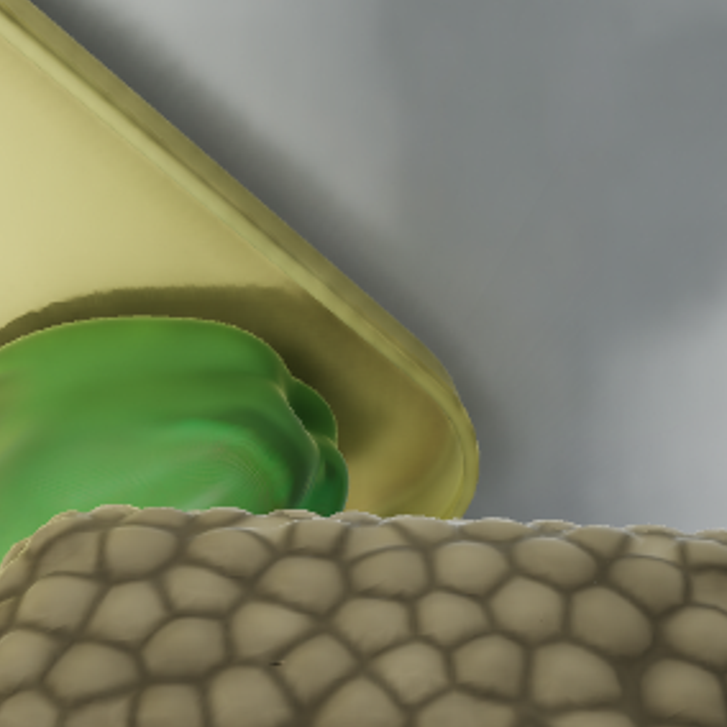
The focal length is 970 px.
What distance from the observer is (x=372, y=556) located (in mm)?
95

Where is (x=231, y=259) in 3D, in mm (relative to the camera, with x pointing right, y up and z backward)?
(-28, 22, -213)

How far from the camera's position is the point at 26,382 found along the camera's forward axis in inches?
8.08

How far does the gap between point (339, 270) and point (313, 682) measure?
0.14 m

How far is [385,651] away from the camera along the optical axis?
0.09 metres

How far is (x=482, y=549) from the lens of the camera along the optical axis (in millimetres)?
96

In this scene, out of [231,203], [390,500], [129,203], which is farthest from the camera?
[390,500]

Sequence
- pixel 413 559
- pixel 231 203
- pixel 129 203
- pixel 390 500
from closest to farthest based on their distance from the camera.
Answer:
pixel 413 559
pixel 231 203
pixel 129 203
pixel 390 500

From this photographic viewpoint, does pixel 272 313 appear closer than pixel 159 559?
No

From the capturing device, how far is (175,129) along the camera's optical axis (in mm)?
190

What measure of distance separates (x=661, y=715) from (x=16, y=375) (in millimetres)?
162

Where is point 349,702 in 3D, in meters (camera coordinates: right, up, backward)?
(-0.001, -0.029, -0.080)

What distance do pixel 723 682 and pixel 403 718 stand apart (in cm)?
2.9

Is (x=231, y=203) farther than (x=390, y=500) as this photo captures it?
No

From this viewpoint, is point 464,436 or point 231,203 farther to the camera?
point 464,436

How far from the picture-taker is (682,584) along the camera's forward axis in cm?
9.2

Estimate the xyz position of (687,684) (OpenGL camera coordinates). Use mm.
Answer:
(29, -28, -82)

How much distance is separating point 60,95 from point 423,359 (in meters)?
0.09

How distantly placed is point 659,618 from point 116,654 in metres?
0.05

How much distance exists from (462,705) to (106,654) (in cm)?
3.2

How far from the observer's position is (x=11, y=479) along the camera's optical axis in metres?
0.20

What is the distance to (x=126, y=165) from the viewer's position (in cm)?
20.0

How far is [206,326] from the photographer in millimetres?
206
